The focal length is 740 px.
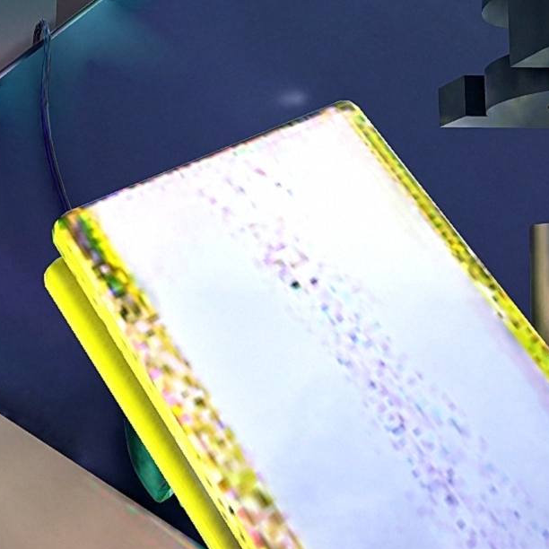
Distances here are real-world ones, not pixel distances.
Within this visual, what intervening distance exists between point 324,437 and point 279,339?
0.015 metres

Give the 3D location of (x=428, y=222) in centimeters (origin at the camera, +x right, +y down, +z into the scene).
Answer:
(2.6, -0.9, 12.5)

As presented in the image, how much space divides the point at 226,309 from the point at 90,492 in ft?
0.336

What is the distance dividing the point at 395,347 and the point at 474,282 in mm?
20

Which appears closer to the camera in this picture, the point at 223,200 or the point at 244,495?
the point at 244,495

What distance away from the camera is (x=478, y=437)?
0.109 meters

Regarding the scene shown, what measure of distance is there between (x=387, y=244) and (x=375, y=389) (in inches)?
1.00

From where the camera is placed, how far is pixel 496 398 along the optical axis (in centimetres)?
11.3

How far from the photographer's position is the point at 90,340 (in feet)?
0.371

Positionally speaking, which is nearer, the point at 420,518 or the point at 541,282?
the point at 420,518

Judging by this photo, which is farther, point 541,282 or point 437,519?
point 541,282

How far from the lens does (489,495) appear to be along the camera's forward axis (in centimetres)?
10.5

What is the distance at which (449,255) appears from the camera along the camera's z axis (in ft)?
0.403

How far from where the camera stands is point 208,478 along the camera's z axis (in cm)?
9.7

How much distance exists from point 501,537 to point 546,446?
0.055 feet

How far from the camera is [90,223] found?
108mm

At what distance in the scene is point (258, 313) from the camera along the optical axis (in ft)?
0.355

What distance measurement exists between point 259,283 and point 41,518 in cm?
10.7

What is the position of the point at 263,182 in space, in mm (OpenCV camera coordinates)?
(-2, -15, 119)

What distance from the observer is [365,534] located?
0.098m

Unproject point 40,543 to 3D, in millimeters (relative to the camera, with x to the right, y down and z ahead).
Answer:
(-57, 66, 178)
